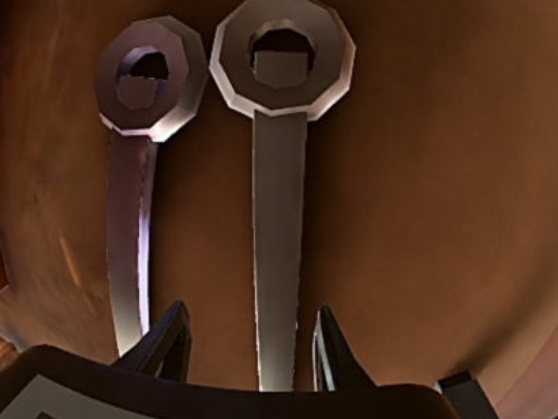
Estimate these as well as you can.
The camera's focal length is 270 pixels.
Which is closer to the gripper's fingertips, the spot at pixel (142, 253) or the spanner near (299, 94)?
spot at pixel (142, 253)
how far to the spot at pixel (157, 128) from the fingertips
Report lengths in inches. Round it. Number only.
4
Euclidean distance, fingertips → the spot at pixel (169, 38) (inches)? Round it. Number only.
5
